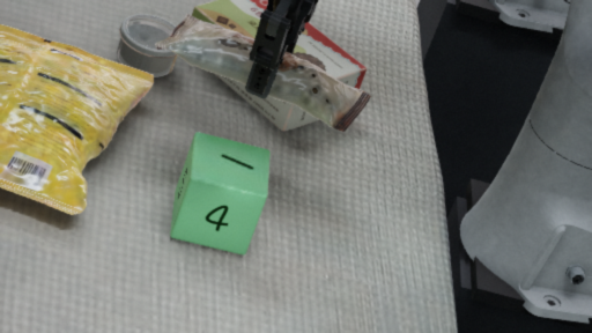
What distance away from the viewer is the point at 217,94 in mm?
2155

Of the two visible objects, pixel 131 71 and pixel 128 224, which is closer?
pixel 128 224

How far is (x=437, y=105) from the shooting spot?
251.6cm

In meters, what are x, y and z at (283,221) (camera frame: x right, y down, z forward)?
(-0.011, 0.050, 2.023)

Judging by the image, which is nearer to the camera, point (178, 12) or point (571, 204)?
point (571, 204)

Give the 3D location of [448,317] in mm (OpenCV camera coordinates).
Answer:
(134, 133, 1983)

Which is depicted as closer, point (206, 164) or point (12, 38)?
point (206, 164)

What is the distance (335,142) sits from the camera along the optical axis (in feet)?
7.055

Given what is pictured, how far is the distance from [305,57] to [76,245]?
0.364 meters

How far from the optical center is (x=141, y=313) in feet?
6.102

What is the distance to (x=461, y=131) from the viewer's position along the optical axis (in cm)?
253.4

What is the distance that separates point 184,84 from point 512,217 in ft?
1.156

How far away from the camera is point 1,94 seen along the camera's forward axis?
1962 millimetres

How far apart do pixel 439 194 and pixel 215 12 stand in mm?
281

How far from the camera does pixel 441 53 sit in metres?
2.476

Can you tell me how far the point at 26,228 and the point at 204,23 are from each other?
27.8 cm

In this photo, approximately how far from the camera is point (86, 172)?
6.535 feet

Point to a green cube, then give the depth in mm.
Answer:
[208,204], 1927 mm
